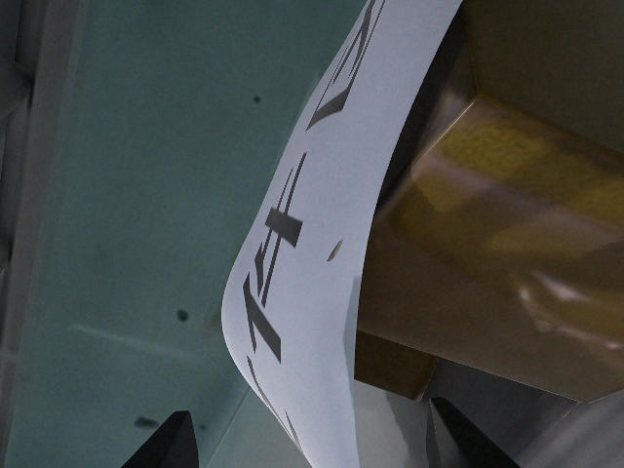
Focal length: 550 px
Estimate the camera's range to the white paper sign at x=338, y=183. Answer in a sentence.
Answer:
The camera sees the white paper sign at x=338, y=183 at a depth of 15.5 centimeters.
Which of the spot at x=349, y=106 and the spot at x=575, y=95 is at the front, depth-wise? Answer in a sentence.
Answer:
For the spot at x=349, y=106 versus the spot at x=575, y=95, closer to the camera is the spot at x=575, y=95.
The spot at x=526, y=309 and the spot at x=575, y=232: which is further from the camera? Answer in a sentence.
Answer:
Comparing how far the spot at x=526, y=309 and the spot at x=575, y=232 are from the camera, the farther is the spot at x=526, y=309.
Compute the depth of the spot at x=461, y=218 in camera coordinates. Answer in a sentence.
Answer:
The z-distance from the camera to the spot at x=461, y=218 is 12.2 centimeters.
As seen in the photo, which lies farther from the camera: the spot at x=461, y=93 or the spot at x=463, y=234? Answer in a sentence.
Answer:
Of the spot at x=461, y=93 and the spot at x=463, y=234, the more distant from the viewpoint is the spot at x=463, y=234.
